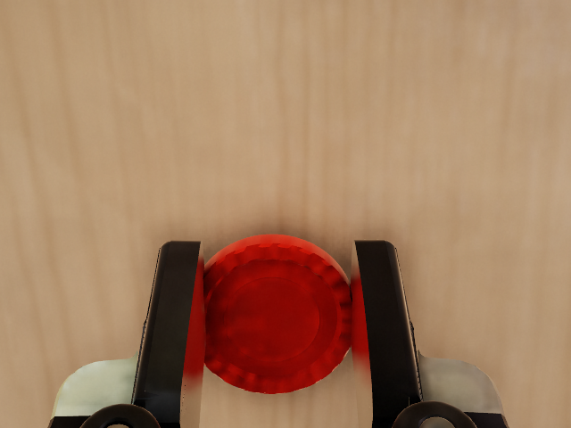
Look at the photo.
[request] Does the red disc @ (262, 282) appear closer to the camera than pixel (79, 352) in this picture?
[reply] Yep.
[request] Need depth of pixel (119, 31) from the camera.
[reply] About 144 millimeters.
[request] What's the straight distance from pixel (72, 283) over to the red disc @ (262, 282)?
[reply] About 47 millimeters.
